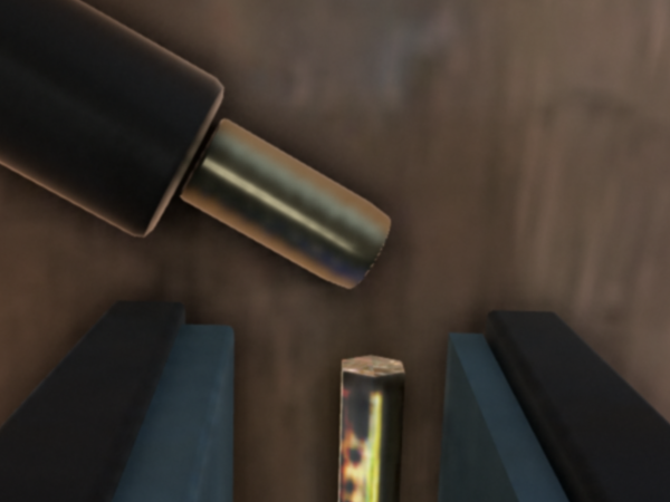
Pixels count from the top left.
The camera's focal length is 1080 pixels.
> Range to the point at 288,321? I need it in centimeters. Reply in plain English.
From the lens, the point at 288,321 is about 6.9 cm away.
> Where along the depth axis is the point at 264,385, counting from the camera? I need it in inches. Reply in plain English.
The estimated depth of the point at 264,385 from the camera is 2.8 in.
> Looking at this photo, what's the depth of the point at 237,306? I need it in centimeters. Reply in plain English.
In this image, the depth of the point at 237,306 is roughly 6.9 cm.
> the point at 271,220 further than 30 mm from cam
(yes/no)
yes
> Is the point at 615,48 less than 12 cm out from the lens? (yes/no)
yes
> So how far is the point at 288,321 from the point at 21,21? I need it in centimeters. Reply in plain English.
The direct distance between the point at 288,321 and the point at 21,21 works out to 2.5 cm.
